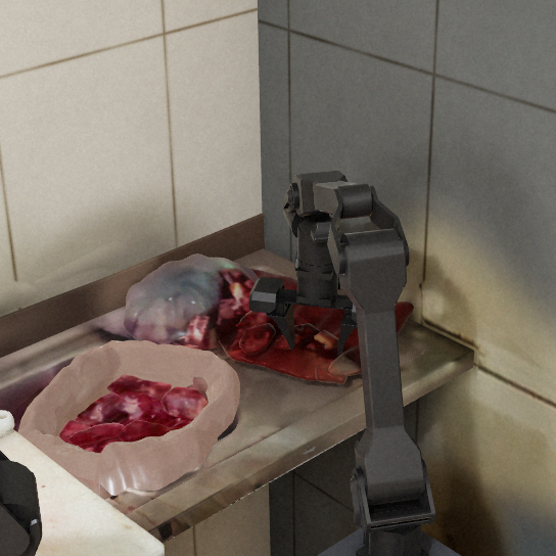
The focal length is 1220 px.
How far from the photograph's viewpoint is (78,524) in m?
1.521

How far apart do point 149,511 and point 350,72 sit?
0.767 metres

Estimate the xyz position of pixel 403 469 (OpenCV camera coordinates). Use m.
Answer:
(0.145, 0.222, 1.413)

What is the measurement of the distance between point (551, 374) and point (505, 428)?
0.153 meters

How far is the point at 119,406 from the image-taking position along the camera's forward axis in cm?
186.7

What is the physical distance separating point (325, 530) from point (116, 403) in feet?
2.254

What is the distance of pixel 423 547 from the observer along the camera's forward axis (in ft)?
4.910

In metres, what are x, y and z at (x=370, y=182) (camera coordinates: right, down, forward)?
(0.149, -0.154, 1.964)

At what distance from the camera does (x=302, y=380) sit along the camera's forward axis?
1.848 meters

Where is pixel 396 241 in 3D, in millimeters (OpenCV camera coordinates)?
(135, -41, 1393)

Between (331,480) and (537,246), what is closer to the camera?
(537,246)

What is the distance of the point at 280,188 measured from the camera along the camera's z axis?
214.4cm

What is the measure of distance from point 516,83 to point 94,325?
0.779 meters

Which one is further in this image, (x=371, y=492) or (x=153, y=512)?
(x=153, y=512)

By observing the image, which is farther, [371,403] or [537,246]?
[537,246]

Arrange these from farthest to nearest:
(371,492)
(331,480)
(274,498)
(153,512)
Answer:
(274,498), (331,480), (153,512), (371,492)

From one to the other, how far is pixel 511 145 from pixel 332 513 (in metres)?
0.932

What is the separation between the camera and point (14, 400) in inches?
72.87

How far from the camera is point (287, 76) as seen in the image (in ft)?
6.660

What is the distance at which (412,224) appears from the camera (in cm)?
192.4

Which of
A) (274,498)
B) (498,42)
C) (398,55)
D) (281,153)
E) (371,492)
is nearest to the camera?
(371,492)

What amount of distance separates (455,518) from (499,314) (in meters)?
0.430

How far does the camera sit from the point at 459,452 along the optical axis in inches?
79.52
